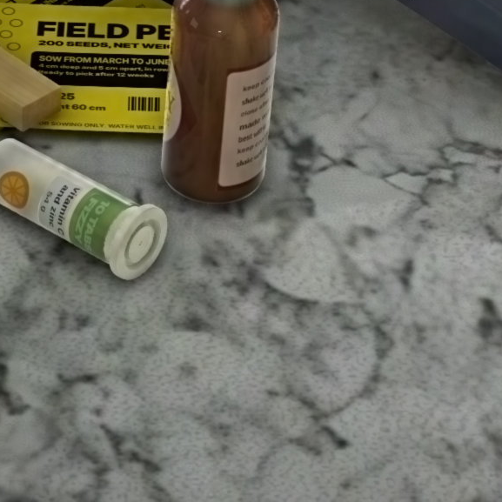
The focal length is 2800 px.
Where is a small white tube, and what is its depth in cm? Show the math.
Position in the image: (33, 190)
Edge pixels: (39, 225), (70, 167)
Size in the image = sqrt((70 - 39)^2 + (225 - 167)^2) = 66 px
True size ≈ 2.9 cm
Depth = focal length * true size / size in the image = 2800 * 2.9 / 66 = 123.0 cm
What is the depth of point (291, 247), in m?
1.276
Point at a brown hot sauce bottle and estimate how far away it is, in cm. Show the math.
Position in the image: (220, 104)
Edge pixels: (169, 46), (275, 55)
Size in the image = sqrt((275 - 169)^2 + (55 - 46)^2) = 106 px
True size ≈ 4.8 cm
Depth = focal length * true size / size in the image = 2800 * 4.8 / 106 = 126.8 cm
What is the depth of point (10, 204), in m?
1.267
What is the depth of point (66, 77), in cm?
136.0
